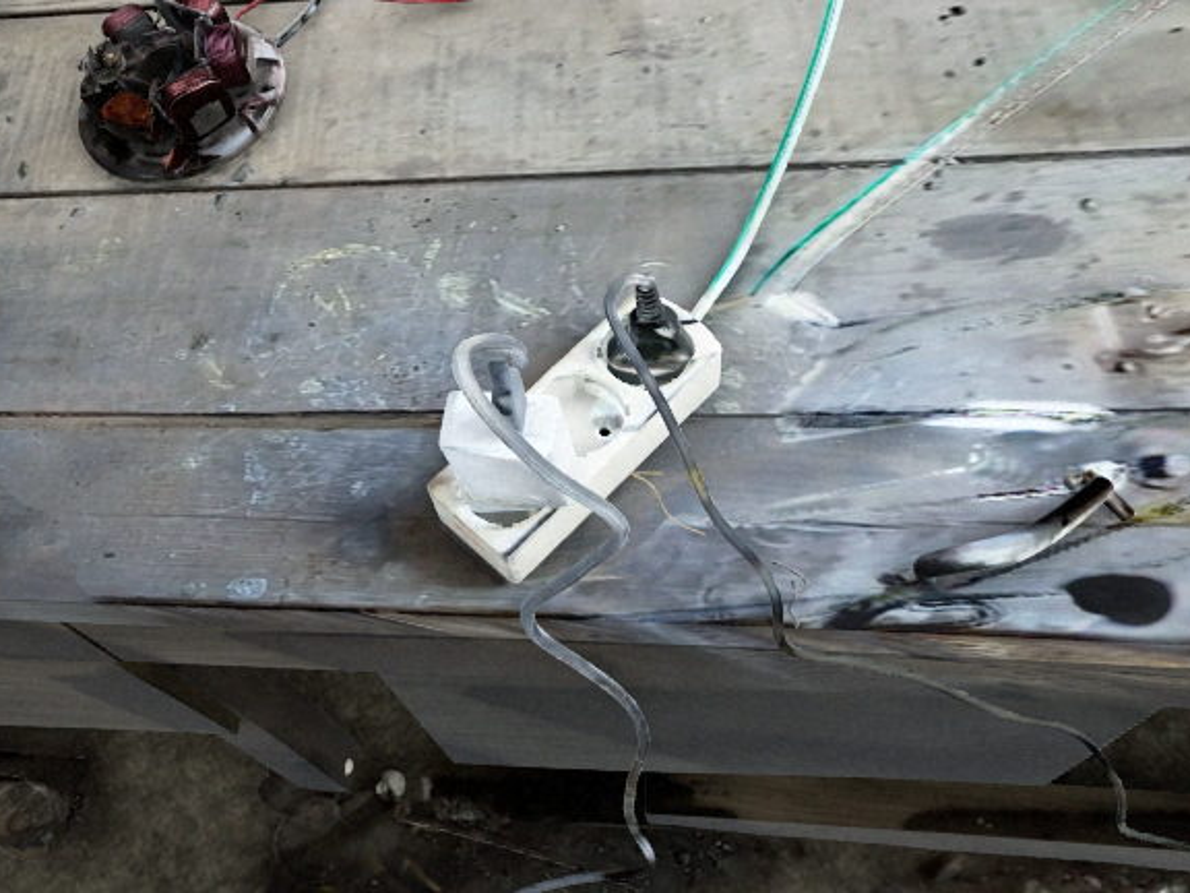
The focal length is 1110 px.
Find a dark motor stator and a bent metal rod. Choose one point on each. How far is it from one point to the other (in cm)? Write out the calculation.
Dark motor stator: pixel (189, 120), depth ≈ 58.2 cm
Bent metal rod: pixel (1079, 511), depth ≈ 43.0 cm
Difference across the image ≈ 43.4 cm
Depth difference = 58.2 - 43.0 = 15.2 cm
Total distance = √(difference across the image² + depth difference²) = √(43.4² + 15.2²) = 46.0 cm
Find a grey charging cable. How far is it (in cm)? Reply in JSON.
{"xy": [618, 524], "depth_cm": 38.0}
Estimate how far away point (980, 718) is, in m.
0.569
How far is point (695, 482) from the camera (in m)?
0.399
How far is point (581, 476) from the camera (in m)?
0.448
